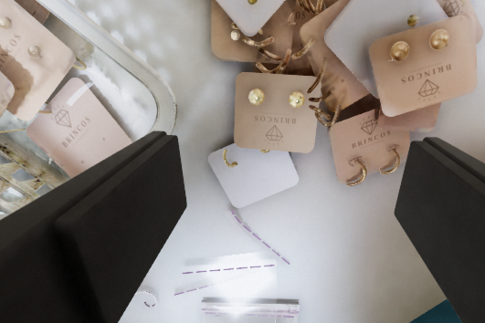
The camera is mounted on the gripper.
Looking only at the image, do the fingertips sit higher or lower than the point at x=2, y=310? higher
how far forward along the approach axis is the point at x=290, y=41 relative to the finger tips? about 0.113 meters
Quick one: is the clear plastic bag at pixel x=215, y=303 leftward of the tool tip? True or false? true
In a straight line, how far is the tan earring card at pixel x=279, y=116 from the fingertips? about 0.097 meters
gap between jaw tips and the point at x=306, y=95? about 0.099 meters
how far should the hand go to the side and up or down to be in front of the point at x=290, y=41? right: 0.001 meters, up: 0.034 meters
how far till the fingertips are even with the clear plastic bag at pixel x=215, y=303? about 0.075 meters
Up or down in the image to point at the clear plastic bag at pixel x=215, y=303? down
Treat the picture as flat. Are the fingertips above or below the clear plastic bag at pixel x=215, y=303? above
